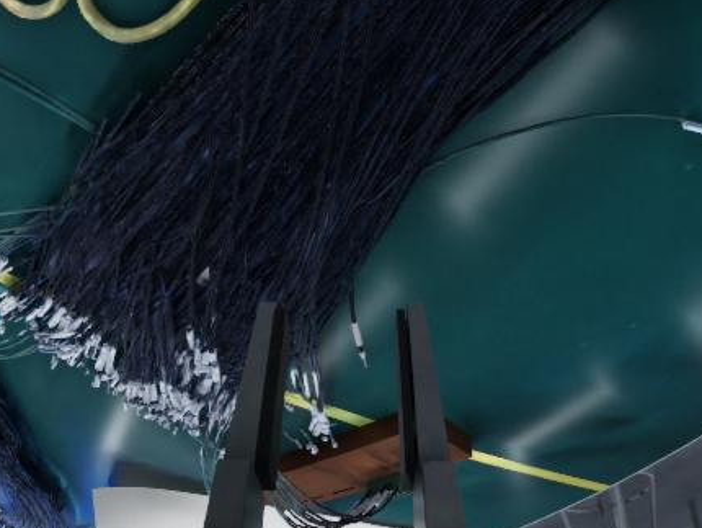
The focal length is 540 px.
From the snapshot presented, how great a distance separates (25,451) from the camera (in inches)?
14.54

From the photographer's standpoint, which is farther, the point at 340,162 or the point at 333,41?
the point at 340,162

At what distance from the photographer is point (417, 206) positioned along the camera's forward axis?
0.622 feet

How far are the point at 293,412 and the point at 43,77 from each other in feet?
0.696

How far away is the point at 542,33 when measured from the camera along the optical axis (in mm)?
126

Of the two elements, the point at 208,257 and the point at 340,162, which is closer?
the point at 340,162

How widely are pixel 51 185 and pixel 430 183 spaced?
146 millimetres

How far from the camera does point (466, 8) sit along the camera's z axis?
0.390ft

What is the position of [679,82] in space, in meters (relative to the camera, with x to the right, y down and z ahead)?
(0.108, -0.059, 0.147)

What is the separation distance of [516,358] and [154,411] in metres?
0.204

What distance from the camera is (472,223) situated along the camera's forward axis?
193mm

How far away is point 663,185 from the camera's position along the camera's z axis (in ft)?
0.575

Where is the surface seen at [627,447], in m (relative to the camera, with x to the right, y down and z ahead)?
(0.187, 0.125, 0.318)

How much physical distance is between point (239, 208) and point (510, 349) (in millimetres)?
147

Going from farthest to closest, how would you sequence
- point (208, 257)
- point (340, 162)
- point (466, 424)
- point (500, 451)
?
point (500, 451) > point (466, 424) > point (208, 257) > point (340, 162)

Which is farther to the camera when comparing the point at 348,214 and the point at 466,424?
the point at 466,424

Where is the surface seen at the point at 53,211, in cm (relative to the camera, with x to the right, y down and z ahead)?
(-11.7, -2.0, 19.0)

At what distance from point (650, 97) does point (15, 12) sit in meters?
0.207

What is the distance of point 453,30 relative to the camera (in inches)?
4.84

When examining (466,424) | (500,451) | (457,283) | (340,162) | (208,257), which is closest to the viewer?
(340,162)

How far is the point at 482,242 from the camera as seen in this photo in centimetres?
20.0

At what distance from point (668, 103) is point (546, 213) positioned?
60 mm

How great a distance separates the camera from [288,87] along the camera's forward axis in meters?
0.136
